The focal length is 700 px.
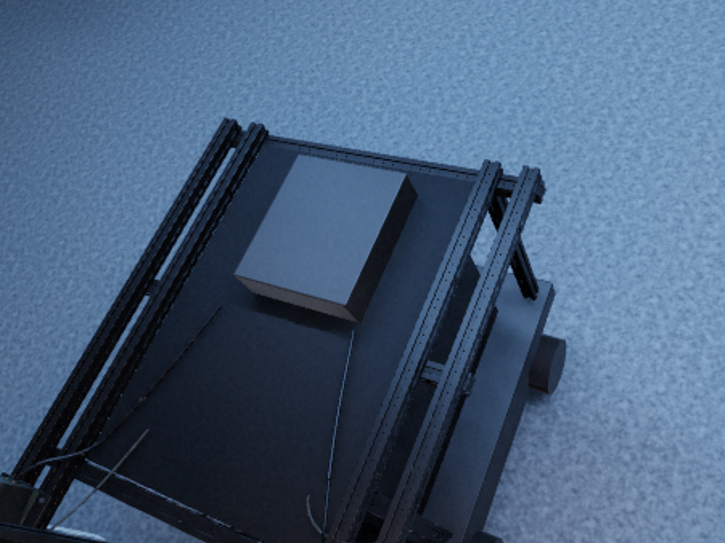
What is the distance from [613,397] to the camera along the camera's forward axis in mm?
1683

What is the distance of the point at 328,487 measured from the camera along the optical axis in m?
1.06

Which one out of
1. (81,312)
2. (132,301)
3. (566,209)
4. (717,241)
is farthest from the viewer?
(81,312)

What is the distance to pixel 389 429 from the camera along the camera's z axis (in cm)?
104.6

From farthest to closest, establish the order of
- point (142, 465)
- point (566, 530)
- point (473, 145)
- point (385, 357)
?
point (473, 145), point (566, 530), point (142, 465), point (385, 357)

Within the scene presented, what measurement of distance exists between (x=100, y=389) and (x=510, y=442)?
907 millimetres

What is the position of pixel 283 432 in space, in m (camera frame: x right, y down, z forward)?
(-0.121, 0.254, 1.137)

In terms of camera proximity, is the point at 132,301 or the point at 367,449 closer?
the point at 367,449

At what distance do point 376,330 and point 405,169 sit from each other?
1.062ft

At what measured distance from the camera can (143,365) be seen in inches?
51.33

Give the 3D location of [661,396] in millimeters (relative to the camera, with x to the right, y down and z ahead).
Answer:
(723, 301, 1641)

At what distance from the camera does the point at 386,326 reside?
115.6cm

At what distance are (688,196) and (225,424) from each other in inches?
54.12

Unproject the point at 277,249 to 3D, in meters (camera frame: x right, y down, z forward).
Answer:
(-0.143, -0.038, 1.224)

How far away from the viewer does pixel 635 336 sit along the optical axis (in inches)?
68.09

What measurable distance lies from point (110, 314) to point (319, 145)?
1.651 ft

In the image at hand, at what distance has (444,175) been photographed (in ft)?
4.14

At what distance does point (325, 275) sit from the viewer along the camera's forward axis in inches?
45.74

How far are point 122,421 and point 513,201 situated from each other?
76.2 cm

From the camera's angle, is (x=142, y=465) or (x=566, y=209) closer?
(x=142, y=465)

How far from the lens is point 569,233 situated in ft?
6.33

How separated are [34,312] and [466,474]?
1740 millimetres

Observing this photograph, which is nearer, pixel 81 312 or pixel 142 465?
pixel 142 465
